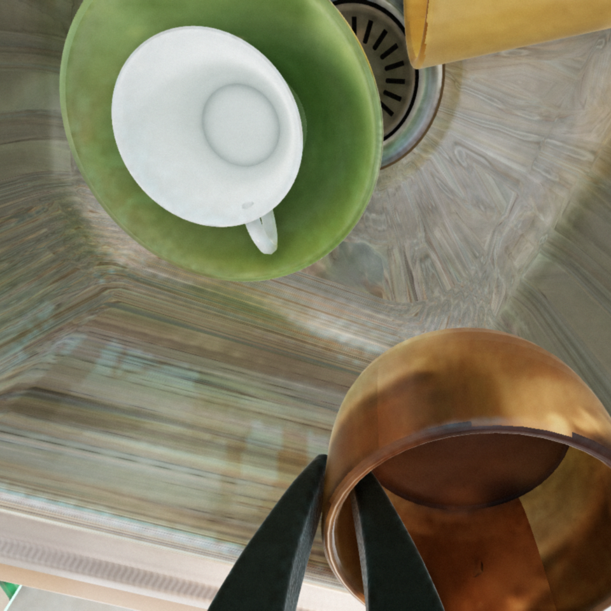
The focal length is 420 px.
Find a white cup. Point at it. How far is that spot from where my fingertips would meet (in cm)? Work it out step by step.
Where the fingertips would meet: pixel (338, 465), depth ≈ 16.6 cm
White cup: pixel (219, 100), depth ≈ 25.5 cm
Ahead = object depth - fingertip depth = 25.5 - 16.6 = 8.9 cm
Right of the fingertips ≈ -7.7 cm
Down from the fingertips ≈ -18.8 cm
Total distance = √(ahead² + right² + down²) = √(8.9² + (-7.7)² + (-18.8)²) = 22.2 cm
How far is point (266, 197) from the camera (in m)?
0.218
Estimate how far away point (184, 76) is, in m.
0.223
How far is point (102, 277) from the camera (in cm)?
30.0
